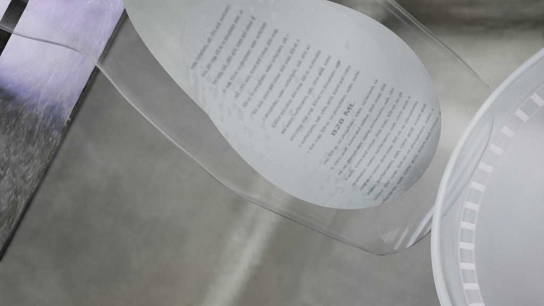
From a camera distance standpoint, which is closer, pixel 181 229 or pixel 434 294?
pixel 434 294

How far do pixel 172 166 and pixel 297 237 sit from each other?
8.6 cm

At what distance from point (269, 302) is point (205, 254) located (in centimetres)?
5.4

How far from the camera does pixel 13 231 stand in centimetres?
35.8

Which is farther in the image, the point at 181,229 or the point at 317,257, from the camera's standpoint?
the point at 181,229

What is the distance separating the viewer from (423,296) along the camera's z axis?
30.3 centimetres

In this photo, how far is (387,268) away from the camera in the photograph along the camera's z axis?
1.074 ft

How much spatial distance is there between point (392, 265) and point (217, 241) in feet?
0.425

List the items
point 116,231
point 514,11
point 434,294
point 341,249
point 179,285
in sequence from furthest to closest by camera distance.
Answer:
1. point 179,285
2. point 116,231
3. point 341,249
4. point 514,11
5. point 434,294

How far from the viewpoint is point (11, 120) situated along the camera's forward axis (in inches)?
18.95

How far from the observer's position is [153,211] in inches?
15.41

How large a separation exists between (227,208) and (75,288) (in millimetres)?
102

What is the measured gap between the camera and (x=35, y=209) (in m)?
0.361

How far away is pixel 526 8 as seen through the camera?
318 mm

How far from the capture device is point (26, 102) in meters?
0.467

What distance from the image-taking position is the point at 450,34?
1.175 ft

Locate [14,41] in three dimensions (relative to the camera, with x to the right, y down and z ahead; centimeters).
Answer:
(-25.2, -10.9, 63.8)

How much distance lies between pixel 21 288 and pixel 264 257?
0.467ft

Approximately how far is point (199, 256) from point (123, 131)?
94 millimetres

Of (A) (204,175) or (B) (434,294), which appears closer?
(B) (434,294)

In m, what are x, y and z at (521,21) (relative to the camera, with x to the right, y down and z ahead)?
(0.122, -0.064, 0.320)

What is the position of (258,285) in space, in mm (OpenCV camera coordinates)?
(-8, 81, 401)

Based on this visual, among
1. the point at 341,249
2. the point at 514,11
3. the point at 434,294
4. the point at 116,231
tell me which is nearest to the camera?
the point at 434,294
